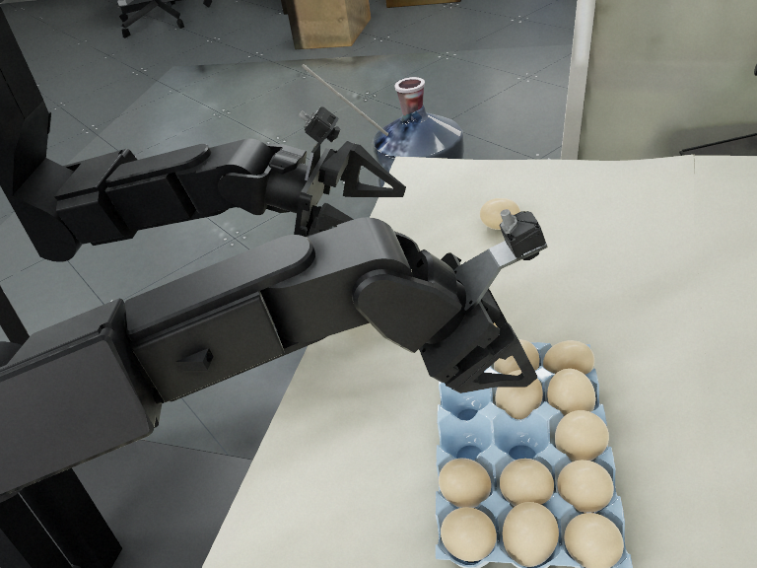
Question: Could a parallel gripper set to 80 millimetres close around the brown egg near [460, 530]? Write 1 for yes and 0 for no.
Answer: 1

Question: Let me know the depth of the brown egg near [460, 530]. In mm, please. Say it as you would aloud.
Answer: Five hundred forty-seven millimetres.

